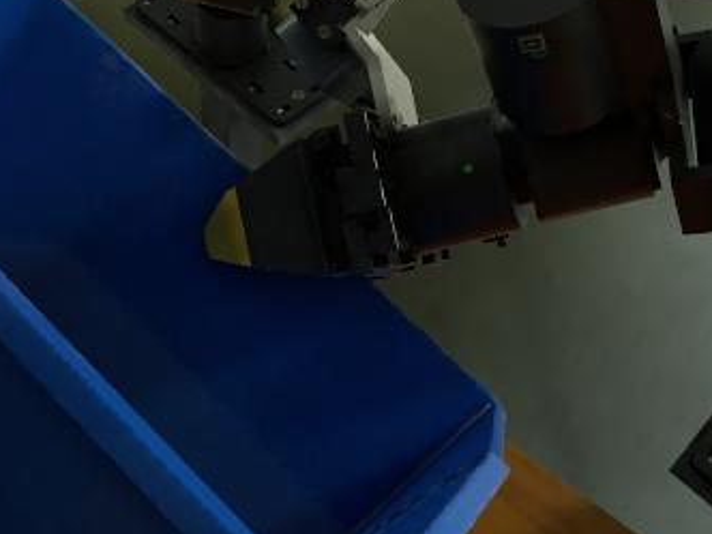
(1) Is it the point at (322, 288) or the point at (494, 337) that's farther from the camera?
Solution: The point at (494, 337)
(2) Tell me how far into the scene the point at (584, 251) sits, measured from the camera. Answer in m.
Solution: 1.96 metres
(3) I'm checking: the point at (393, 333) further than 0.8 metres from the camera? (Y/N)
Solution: N
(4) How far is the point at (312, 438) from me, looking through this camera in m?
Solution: 0.48 metres
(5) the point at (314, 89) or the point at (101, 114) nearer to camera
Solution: The point at (101, 114)
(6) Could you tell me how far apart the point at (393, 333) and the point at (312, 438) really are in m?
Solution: 0.06 metres
